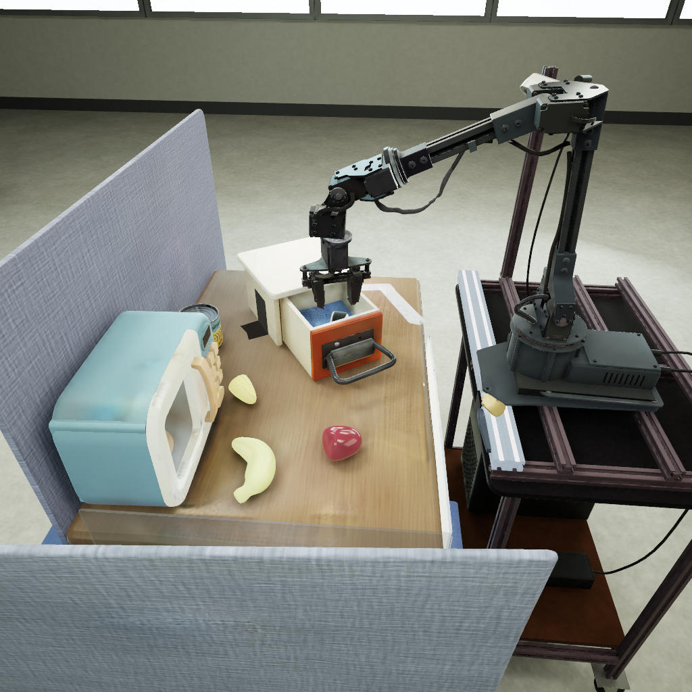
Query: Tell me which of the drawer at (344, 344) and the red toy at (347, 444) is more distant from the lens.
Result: The drawer.
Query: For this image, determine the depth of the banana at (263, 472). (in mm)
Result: 601mm.
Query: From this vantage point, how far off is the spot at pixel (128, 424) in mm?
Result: The spot at pixel (128, 424) sits about 504mm away.
